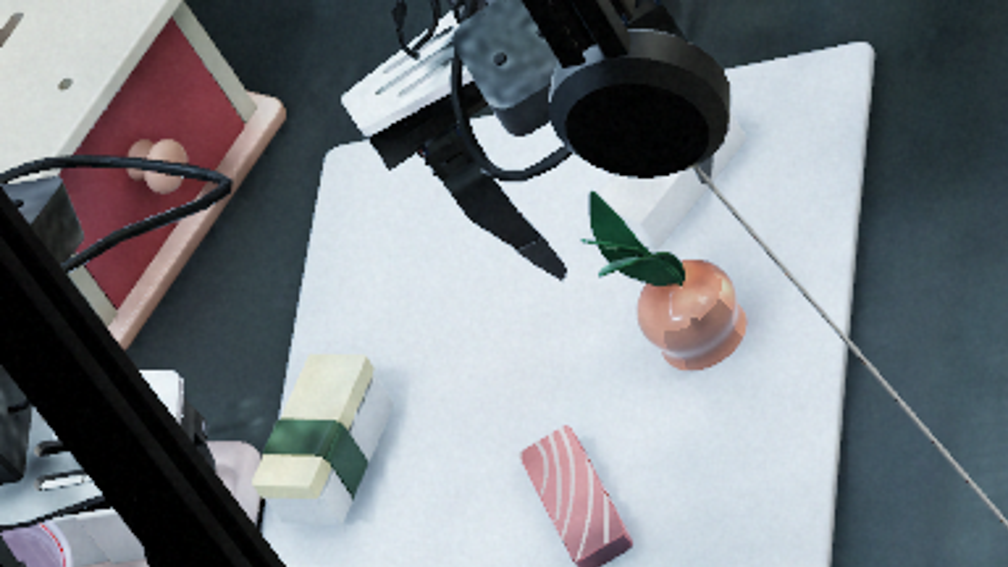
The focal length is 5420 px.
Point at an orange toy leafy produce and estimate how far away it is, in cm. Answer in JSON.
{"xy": [675, 324], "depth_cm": 234.8}
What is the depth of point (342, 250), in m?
2.495
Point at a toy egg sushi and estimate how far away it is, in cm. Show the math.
Pixel: (355, 410)
Endpoints: (288, 522), (360, 354)
Size in the image = √((360 - 288)² + (522 - 354)²) = 183 px
True size ≈ 8.1 cm
Depth = focal length · true size / size in the image = 5420 · 8.1 / 183 = 239.9 cm
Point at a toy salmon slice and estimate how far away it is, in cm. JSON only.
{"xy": [584, 497], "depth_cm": 233.4}
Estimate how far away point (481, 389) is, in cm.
241.1
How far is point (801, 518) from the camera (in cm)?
229.8
